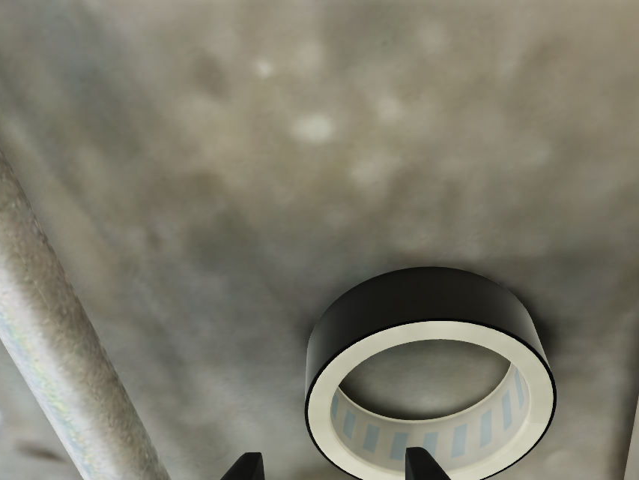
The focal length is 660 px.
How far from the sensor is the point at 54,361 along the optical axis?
0.107 m

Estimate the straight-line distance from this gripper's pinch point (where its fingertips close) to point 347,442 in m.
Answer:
0.021

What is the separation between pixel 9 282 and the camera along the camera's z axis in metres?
0.101

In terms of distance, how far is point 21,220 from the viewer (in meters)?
0.101

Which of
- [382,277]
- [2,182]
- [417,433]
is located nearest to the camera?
[2,182]

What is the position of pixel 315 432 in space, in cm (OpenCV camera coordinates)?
(-0.1, 3.6, 12.5)

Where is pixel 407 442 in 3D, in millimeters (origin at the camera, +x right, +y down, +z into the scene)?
(19, 43, 140)

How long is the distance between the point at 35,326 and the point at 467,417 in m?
0.088

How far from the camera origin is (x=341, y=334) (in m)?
0.116

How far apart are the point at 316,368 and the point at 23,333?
0.158ft

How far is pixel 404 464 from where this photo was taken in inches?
5.31

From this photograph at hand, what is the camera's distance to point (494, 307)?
0.378ft

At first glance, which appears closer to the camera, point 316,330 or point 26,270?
point 26,270

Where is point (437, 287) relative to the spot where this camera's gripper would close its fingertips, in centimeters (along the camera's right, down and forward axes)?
(1.8, -3.1, 0.6)

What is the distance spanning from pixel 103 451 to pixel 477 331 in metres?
0.067

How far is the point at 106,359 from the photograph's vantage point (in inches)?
4.55

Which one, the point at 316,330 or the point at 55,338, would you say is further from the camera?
the point at 316,330

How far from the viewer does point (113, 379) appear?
11.6 cm

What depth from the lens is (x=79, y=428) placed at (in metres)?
0.113

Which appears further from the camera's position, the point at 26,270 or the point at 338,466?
the point at 338,466

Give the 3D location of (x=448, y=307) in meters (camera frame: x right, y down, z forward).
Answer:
(0.022, 0.011, 0.112)

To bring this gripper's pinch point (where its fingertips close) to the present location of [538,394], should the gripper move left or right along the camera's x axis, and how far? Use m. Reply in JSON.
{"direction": "right", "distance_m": 0.037}

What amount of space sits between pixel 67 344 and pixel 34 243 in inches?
0.68

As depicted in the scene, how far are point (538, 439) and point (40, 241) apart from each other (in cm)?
9.6

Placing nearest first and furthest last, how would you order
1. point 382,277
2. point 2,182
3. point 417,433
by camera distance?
point 2,182, point 382,277, point 417,433

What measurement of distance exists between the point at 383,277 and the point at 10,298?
62 millimetres
